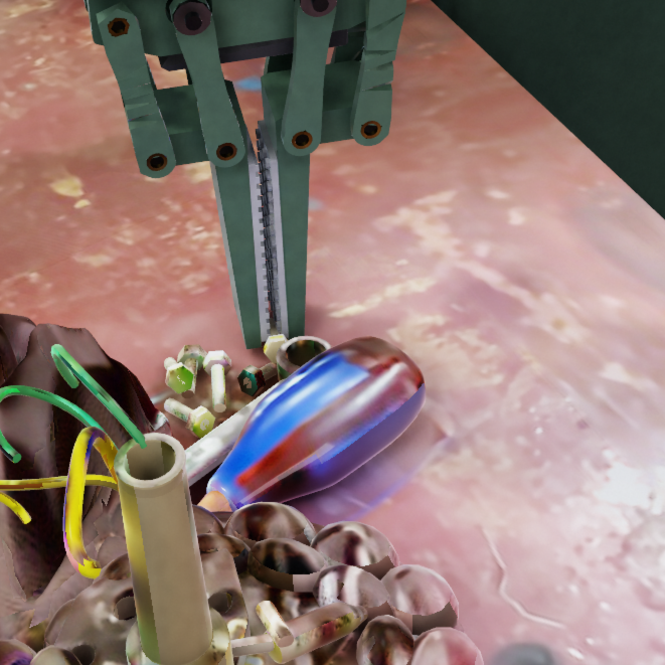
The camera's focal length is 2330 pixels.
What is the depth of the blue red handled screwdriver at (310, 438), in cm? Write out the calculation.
Real size ≈ 3.4 cm
Edge pixels: (273, 389), (341, 479)
Size in the image = √((341 - 273)² + (479 - 389)²) = 113 px
Distance = focal length · real size / size in the image = 2330 · 3.4 / 113 = 70.1 cm
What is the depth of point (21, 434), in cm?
60.0
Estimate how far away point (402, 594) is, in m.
0.582
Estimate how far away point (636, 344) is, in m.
0.710
